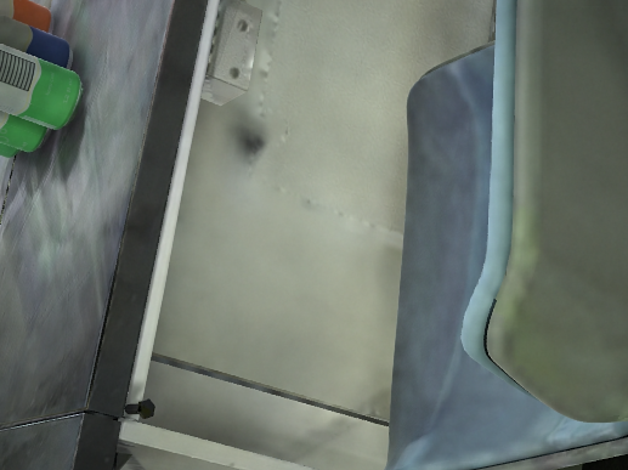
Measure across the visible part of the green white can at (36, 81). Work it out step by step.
Real size ≈ 6.6 cm
Endpoints: (23, 118), (45, 60)
Size in the image = √((45 − 23)² + (118 − 60)²) = 62 px
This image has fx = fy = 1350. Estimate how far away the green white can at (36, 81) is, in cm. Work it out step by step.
Distance = focal length × real size ÷ size in the image = 1350 × 6.6 ÷ 62 = 143.7 cm
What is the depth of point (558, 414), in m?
1.208
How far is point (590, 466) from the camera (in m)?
2.057
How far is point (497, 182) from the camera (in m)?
0.904
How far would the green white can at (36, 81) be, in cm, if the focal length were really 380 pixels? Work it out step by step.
Distance = focal length × real size ÷ size in the image = 380 × 6.6 ÷ 62 = 40.5 cm
